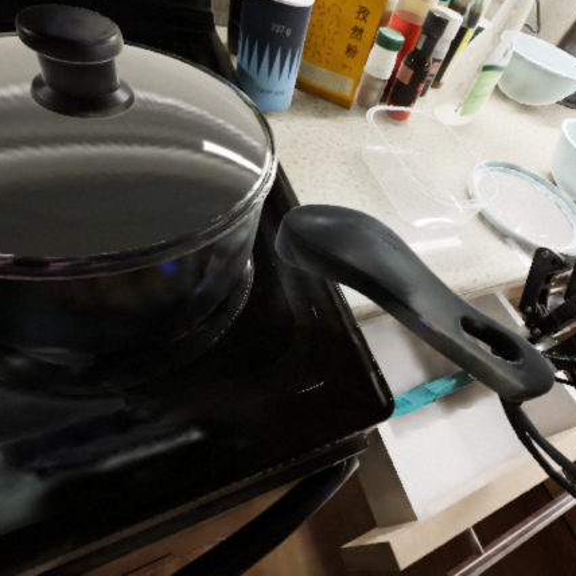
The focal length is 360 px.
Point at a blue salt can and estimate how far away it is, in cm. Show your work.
Pixel: (264, 66)
Edge pixels: (239, 35), (302, 50)
Span in the image = sqrt((302 - 239)**2 + (50 - 35)**2) = 65 px
Actual span ~ 8.1 cm
Depth = focal length * actual span / span in the image = 360 * 8.1 / 65 = 44.9 cm
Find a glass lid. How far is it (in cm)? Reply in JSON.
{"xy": [23, 193], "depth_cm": 14.0}
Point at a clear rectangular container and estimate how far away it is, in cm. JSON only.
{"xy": [469, 175], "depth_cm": 48.5}
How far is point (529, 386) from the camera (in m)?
0.15
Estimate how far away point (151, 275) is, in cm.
15.8
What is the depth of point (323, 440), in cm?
21.2
